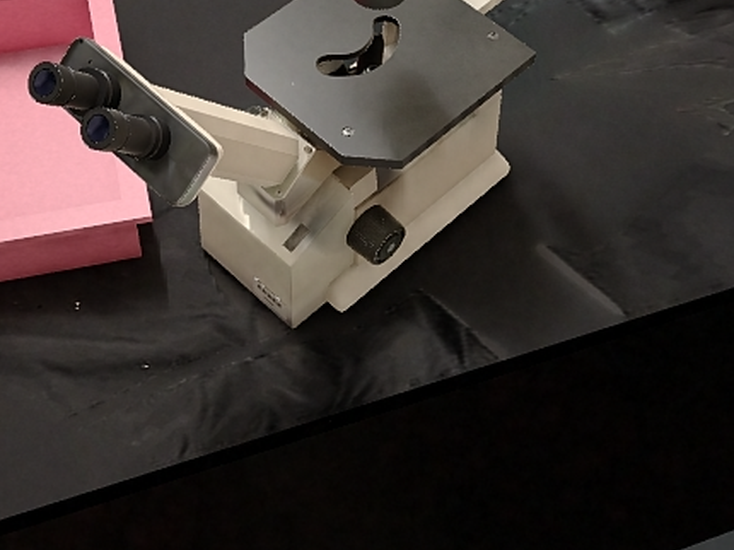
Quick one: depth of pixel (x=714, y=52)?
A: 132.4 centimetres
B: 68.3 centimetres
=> A
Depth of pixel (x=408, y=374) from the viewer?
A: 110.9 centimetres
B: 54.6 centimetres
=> A
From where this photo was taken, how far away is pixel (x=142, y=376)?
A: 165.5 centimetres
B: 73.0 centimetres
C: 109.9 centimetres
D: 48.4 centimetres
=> C
